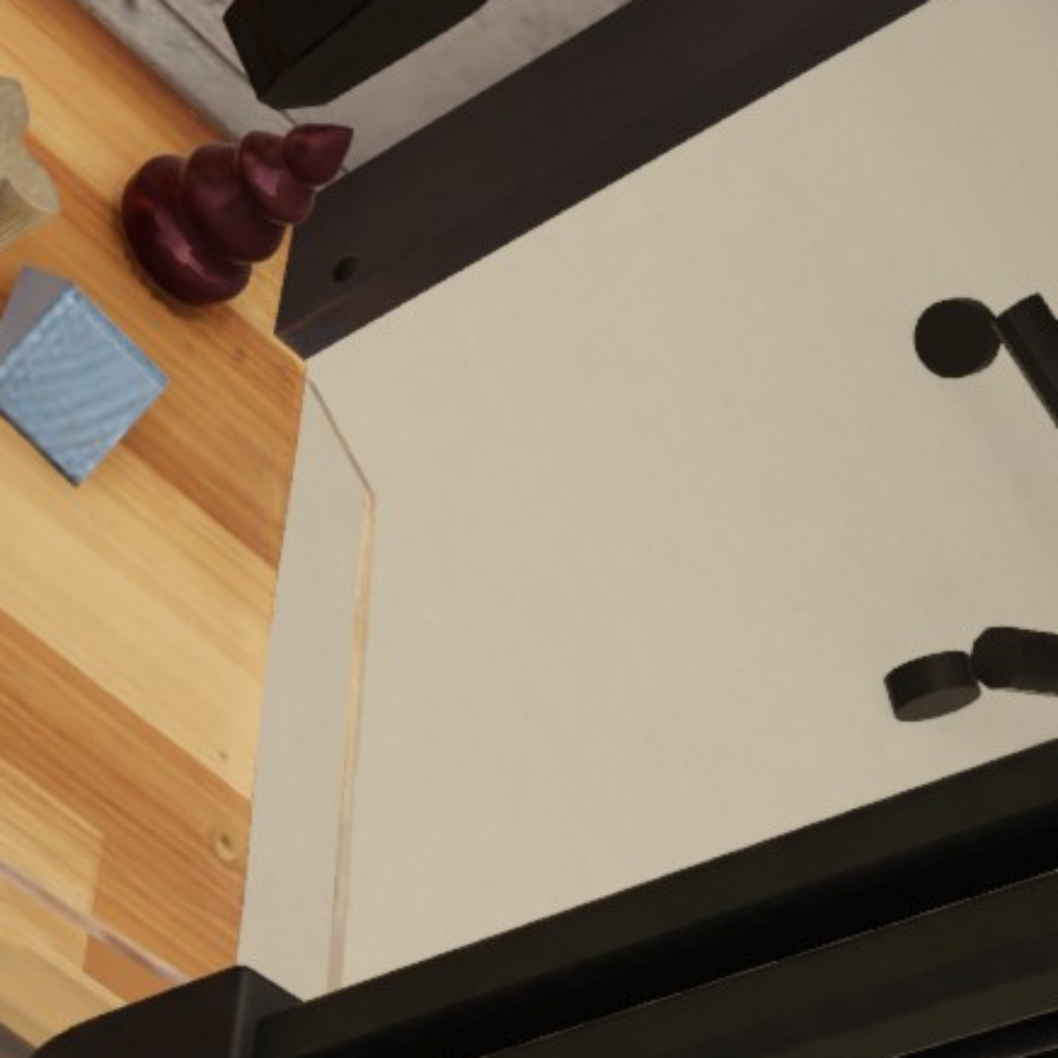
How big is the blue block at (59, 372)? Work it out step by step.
True size ≈ 3.3 cm
Opposite edges: (2, 315), (123, 435)
Size in pixels = sqrt((123 - 2)^2 + (435 - 315)^2) = 170 px
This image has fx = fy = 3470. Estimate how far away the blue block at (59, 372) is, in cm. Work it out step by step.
Distance = focal length * true size / size in pixels = 3470 * 3.3 / 170 = 67.4 cm
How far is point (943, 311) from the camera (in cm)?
242.6
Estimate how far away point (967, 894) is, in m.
0.270
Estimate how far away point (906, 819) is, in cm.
27.0
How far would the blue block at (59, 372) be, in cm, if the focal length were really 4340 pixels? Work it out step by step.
Distance = focal length * true size / size in pixels = 4340 * 3.3 / 170 = 84.2 cm
